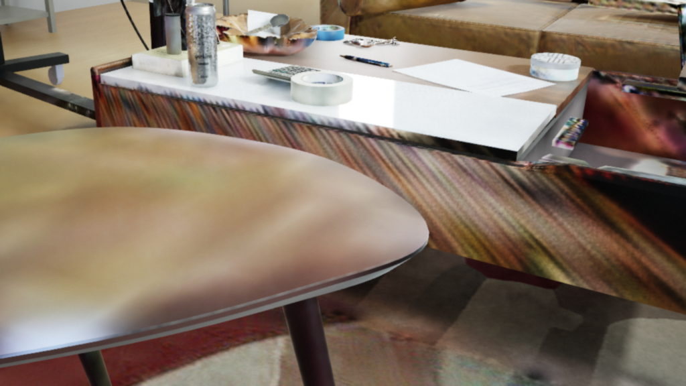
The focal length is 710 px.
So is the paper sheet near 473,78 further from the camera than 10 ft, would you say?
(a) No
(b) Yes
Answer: a
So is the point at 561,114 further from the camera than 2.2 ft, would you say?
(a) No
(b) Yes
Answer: b
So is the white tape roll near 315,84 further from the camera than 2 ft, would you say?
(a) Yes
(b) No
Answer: a
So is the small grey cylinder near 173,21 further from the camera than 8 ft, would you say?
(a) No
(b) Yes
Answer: a
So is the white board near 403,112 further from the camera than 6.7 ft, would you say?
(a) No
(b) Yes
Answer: a
